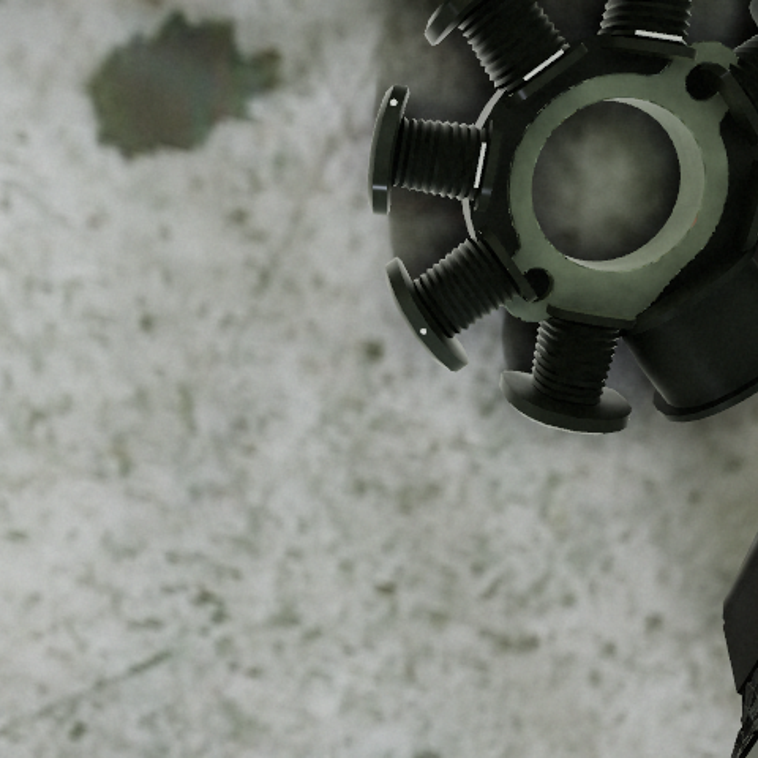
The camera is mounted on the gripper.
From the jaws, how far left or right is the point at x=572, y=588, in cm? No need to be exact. right by 5
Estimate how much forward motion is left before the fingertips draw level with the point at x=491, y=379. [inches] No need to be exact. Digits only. 2
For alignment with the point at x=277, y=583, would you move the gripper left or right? left
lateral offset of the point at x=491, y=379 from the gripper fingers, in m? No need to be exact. right by 0.03
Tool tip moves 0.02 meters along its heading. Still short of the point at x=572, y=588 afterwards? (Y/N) Y.
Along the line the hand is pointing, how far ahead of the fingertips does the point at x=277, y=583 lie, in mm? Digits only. 29
